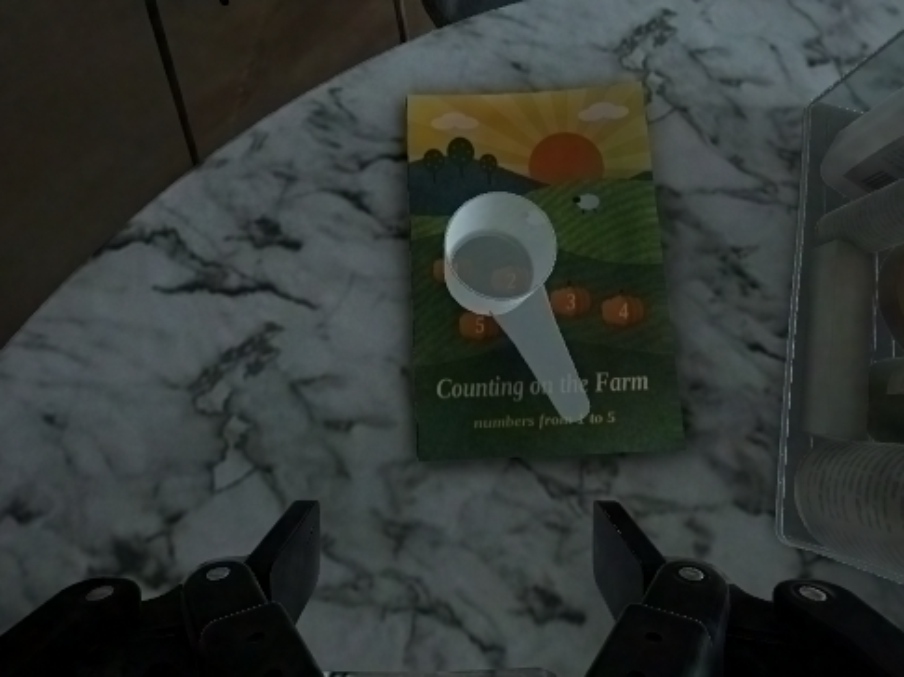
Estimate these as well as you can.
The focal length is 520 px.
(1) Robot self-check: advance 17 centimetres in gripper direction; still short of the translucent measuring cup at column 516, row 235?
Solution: No
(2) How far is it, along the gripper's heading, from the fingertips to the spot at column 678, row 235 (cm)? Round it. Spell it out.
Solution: Thirteen centimetres
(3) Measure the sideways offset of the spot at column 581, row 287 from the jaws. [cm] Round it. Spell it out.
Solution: Six centimetres to the right
